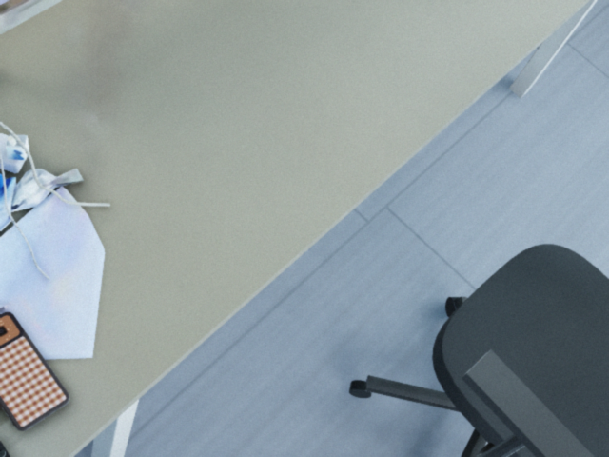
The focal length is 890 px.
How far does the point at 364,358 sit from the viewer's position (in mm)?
2264

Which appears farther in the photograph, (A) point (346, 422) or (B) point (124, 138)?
(A) point (346, 422)

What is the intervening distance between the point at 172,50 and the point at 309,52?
26.7 centimetres

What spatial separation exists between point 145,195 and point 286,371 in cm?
84.8

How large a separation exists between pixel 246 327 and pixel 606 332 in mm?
856

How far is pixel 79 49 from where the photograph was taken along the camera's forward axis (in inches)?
62.84

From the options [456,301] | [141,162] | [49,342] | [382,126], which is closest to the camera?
[49,342]

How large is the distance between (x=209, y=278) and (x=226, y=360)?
0.767 metres

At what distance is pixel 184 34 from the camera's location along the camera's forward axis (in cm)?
166.9

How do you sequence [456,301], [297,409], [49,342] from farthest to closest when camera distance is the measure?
[456,301] → [297,409] → [49,342]

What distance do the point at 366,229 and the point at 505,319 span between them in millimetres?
672

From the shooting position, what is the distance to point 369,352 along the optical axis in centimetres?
227.5

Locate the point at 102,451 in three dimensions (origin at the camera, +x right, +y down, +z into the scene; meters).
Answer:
(-0.409, 0.452, 1.795)

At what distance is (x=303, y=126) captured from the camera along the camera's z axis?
163.6 centimetres

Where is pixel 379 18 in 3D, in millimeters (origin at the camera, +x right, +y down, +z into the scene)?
(153, -428, 1811)

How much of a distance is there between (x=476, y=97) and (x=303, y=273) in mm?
761

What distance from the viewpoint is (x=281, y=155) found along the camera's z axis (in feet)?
5.226

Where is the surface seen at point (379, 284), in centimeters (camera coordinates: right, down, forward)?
(20.0, 14.9, 237.7)

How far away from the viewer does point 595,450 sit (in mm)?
1759

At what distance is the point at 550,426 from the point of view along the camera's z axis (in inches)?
59.79

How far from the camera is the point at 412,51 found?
1.790 metres

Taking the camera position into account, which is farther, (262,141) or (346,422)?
(346,422)

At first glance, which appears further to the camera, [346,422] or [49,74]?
[346,422]
